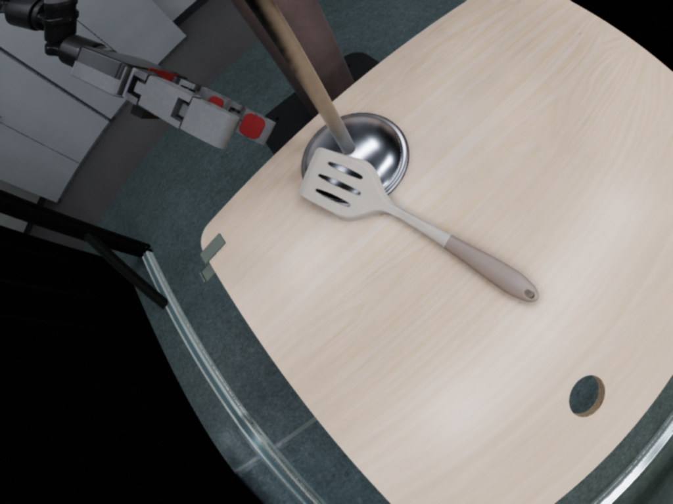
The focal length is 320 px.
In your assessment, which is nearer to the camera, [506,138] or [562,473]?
[562,473]

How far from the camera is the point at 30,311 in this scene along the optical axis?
0.770m

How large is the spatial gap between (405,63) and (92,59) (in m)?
0.433

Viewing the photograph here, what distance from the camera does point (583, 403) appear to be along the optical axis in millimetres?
720

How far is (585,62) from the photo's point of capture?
0.320 metres

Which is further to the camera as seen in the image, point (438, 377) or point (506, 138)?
point (506, 138)

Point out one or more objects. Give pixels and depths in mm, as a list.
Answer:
- slotted spatula (501, 273): 299 mm

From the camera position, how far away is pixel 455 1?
1.221 meters

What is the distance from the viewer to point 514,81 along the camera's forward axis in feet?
1.159

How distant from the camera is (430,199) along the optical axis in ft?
1.173

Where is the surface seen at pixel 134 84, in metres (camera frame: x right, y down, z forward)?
(-0.231, -0.192, 0.276)

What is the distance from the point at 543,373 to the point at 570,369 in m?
0.034

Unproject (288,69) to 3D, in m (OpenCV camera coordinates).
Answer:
(-0.110, -0.421, 0.643)

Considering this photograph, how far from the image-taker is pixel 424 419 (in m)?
0.303

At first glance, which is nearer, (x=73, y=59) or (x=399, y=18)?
(x=73, y=59)

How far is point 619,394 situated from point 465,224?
0.281 m

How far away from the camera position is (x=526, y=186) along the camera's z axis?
323 mm

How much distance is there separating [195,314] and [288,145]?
3.478 feet
